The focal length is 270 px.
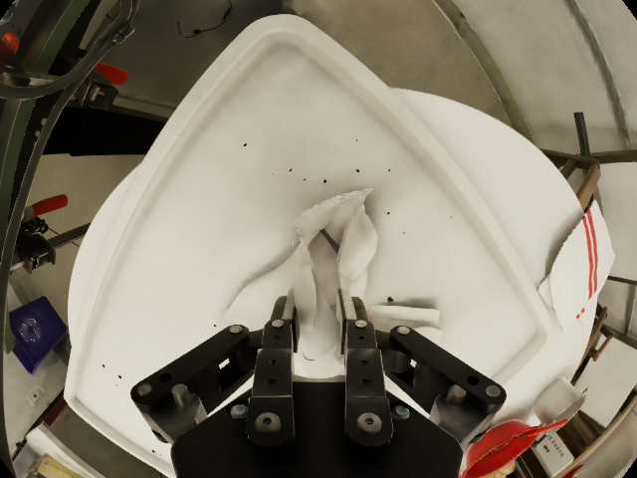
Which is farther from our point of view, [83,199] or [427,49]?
[83,199]

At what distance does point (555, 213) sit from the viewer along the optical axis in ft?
0.693

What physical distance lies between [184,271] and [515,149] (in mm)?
323

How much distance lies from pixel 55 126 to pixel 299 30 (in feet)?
1.063

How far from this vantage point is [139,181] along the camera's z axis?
0.167m

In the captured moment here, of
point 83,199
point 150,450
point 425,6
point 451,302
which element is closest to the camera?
point 451,302

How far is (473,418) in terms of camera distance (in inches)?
2.47

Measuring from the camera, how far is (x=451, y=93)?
81.2cm

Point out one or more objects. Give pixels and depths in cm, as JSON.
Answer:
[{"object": "metal cooking pot", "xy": [554, 398], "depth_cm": 26.4}, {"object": "red striped cloth", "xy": [573, 293], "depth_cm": 22.4}]

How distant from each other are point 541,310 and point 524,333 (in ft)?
0.194

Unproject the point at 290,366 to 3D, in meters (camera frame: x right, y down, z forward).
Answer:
(-0.009, 0.042, 0.081)

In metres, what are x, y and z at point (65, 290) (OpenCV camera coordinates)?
(-1.434, 0.290, 1.002)

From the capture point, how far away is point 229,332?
10.7 cm

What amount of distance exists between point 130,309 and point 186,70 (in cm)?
93.1

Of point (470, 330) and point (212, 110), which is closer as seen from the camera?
point (212, 110)

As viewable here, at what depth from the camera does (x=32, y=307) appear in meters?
0.873

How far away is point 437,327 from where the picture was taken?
0.220 metres

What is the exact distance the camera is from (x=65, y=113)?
19.9 centimetres
